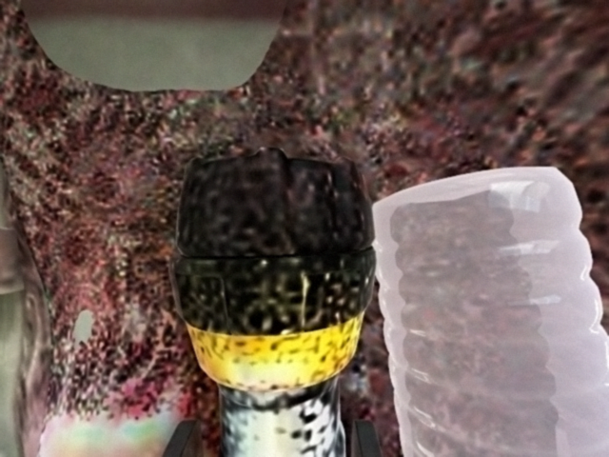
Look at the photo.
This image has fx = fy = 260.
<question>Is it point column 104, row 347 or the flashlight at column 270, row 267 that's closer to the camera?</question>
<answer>The flashlight at column 270, row 267 is closer to the camera.</answer>
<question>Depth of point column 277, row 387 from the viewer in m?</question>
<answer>Roughly 0.064 m from the viewpoint.</answer>
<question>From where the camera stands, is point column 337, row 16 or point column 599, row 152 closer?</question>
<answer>Point column 599, row 152, it seems.</answer>
